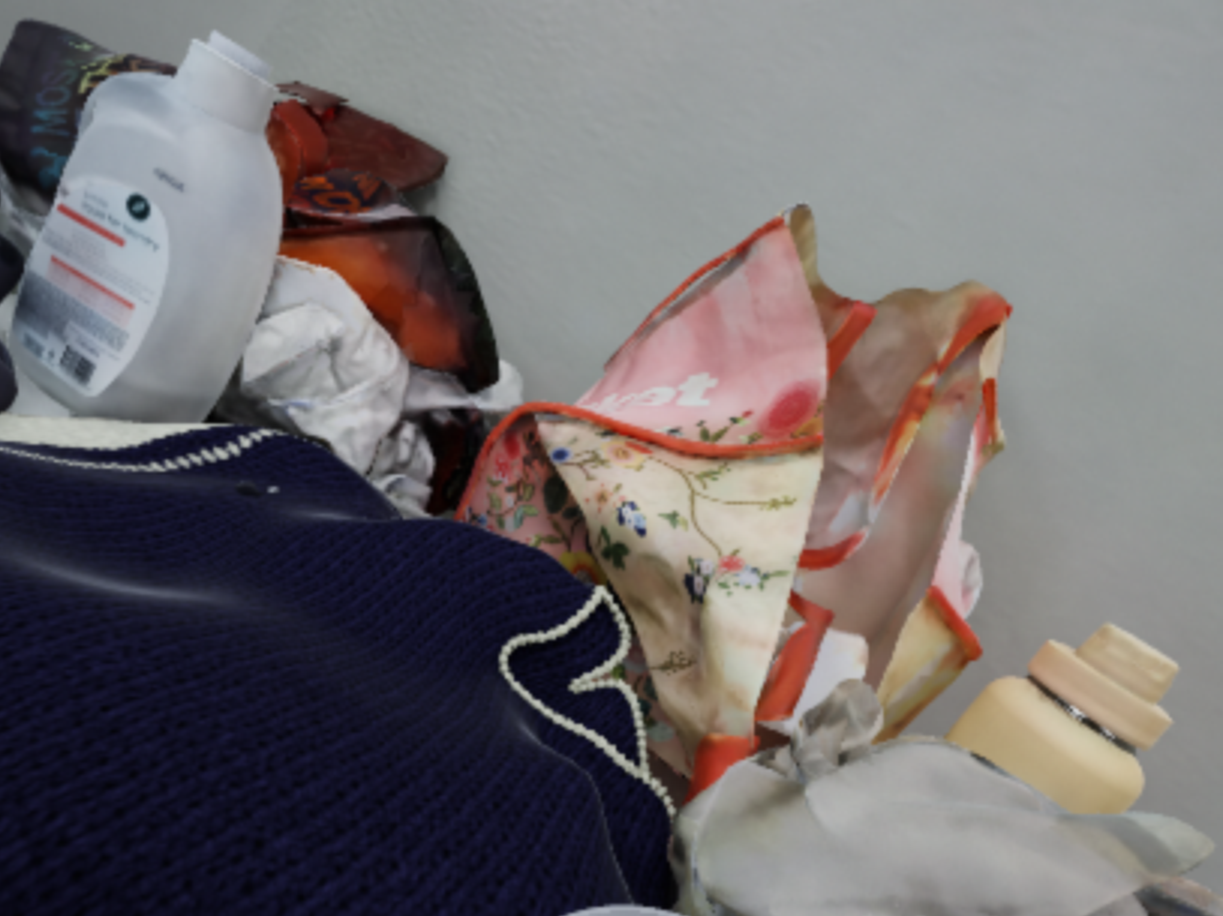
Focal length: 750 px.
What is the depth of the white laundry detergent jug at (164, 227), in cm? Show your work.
Real size ~ 27.8 cm
Edges: (95, 416), (233, 42)
Size in the image = sqrt((233 - 95)**2 + (416 - 42)**2) = 399 px
Depth = focal length * real size / size in the image = 750 * 27.8 / 399 = 52.3 cm
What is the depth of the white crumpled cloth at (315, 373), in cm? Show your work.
Real size ~ 11.0 cm
Edges: (286, 414), (364, 306)
Size in the image = sqrt((364 - 286)**2 + (414 - 306)**2) = 133 px
Depth = focal length * real size / size in the image = 750 * 11.0 / 133 = 62.0 cm
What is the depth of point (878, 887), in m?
0.31
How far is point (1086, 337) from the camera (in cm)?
66.9
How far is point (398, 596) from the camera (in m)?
0.43
